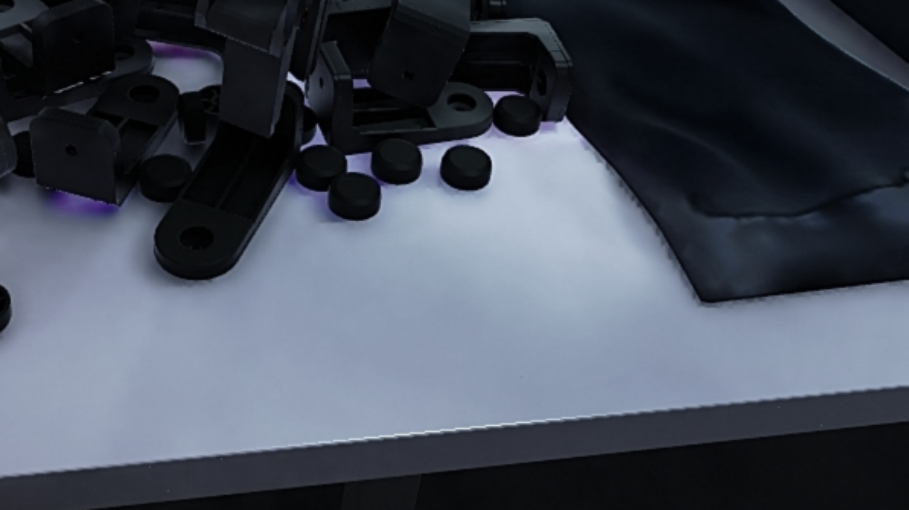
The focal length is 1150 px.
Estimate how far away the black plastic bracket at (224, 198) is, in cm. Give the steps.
Actual size ~ 9.5 cm
Edges: (178, 276), (294, 82)
Size in the image = sqrt((294 - 178)**2 + (276 - 82)**2) = 226 px
Distance = focal length * actual size / size in the image = 1150 * 9.5 / 226 = 48.3 cm
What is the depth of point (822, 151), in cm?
53.5
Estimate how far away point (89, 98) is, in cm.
52.4
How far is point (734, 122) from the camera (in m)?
0.546
